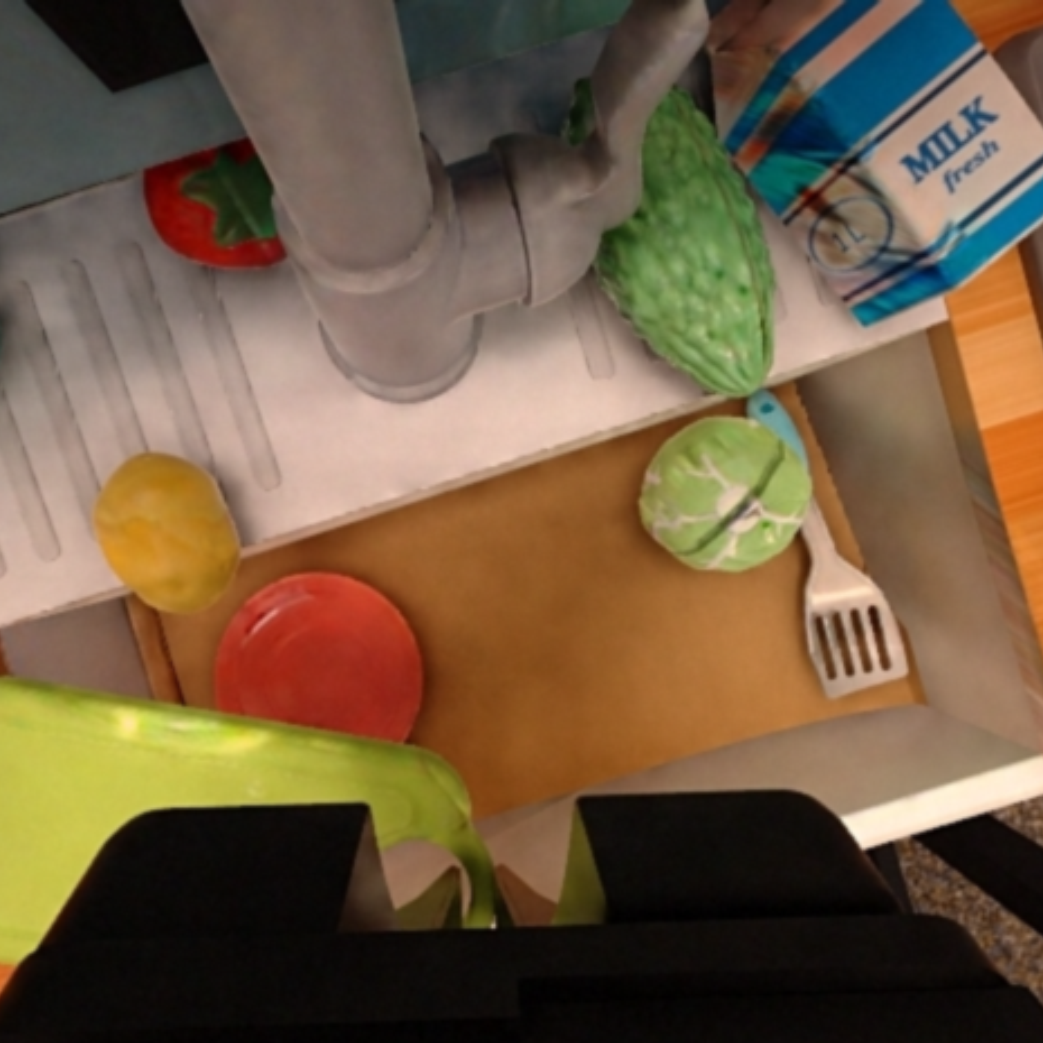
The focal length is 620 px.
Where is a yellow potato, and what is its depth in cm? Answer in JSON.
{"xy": [149, 503], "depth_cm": 16.0}
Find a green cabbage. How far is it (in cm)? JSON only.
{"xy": [759, 503], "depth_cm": 21.6}
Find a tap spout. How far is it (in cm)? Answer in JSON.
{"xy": [330, 167], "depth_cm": 8.2}
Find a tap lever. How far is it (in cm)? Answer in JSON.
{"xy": [557, 243], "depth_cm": 13.4}
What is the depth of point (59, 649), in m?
0.234
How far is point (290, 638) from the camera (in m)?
0.284
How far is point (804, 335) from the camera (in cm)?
18.9
